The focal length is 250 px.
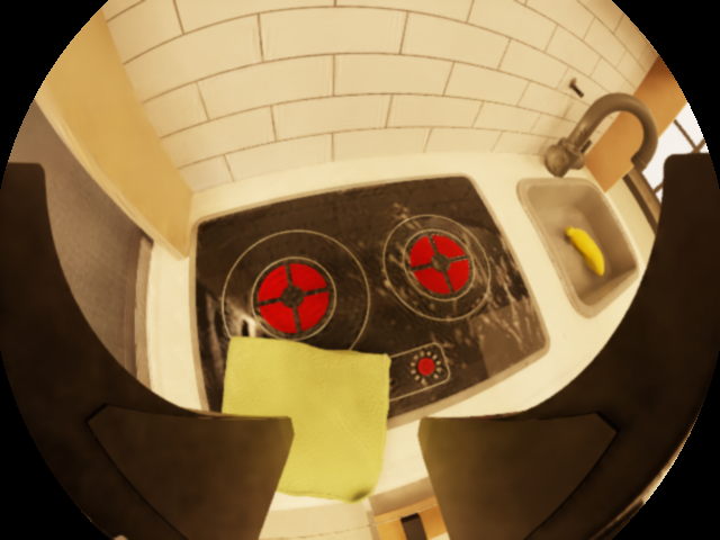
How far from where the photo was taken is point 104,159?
3.05 inches

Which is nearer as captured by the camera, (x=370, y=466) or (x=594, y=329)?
(x=370, y=466)

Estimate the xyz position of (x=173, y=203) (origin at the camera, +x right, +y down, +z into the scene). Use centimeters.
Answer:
(-15.4, -5.5, 16.6)

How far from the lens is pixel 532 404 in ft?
0.501

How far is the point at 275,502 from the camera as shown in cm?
11.5

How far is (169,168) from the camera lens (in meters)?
0.158

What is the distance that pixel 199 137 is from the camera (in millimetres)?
158

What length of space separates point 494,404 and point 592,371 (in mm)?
174

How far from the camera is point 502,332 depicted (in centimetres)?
17.2

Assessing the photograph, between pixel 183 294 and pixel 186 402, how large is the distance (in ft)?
0.276

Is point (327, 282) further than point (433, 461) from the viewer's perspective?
Yes

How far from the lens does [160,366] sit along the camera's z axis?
144 millimetres

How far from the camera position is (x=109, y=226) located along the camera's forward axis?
210 mm

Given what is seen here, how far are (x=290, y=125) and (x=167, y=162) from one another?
0.110m

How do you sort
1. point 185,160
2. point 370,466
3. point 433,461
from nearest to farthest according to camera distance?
point 433,461
point 370,466
point 185,160

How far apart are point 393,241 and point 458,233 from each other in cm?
6.0

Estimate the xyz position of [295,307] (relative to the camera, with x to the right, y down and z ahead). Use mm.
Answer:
(-44, 26, 169)
